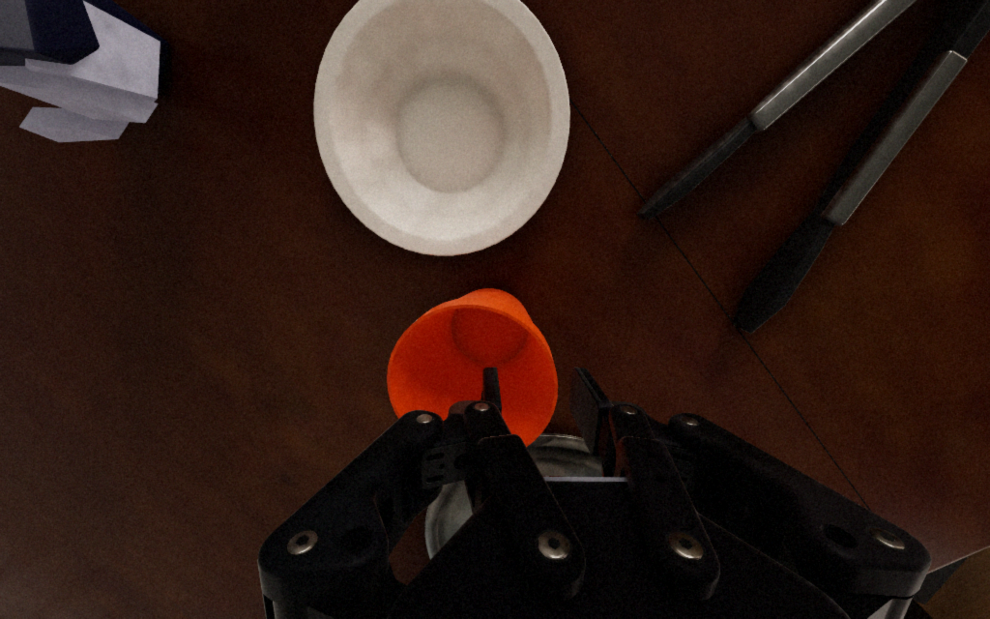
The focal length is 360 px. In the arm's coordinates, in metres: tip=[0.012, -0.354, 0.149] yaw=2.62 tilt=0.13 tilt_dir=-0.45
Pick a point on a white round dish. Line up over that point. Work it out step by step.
White round dish: pixel (466, 120)
Spot straight below the gripper: (530, 338)
Error right in the picture ≈ -0.047 m
Error up in the picture ≈ 0.130 m
Picture right, in the arm's axes = (cos(yaw), sin(yaw)) = (cos(2.62), sin(2.62)) = (-0.867, 0.498)
Picture up, in the arm's axes = (-sin(yaw), cos(yaw)) = (-0.498, -0.867)
Move = error right × picture right + error up × picture up = -0.047 × (-0.867, 0.498) + 0.130 × (-0.498, -0.867) = (-0.024, -0.136) m
Goal = tip + move = (0.012, -0.354) + (-0.024, -0.136) = (-0.012, -0.490) m
Length of the move = √((-0.024)² + (-0.136)²) = 0.138 m
Lined up to begin with (within 0.02 m)? 0.138 ≥ 0.02, so no
